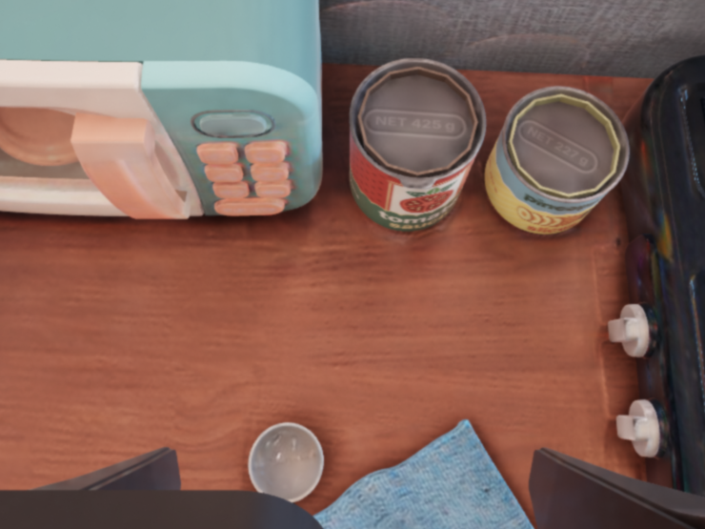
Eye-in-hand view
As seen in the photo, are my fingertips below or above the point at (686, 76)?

Below

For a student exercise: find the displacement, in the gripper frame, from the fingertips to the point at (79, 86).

Left by 10.4 cm / up by 2.4 cm / forward by 15.2 cm

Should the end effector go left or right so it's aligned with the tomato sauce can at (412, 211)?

Right

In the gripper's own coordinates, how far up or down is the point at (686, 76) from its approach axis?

Down by 2.4 cm

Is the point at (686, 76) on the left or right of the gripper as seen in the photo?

Right

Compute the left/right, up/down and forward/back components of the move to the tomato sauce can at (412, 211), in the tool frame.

Right by 2.6 cm / down by 7.4 cm / forward by 21.9 cm

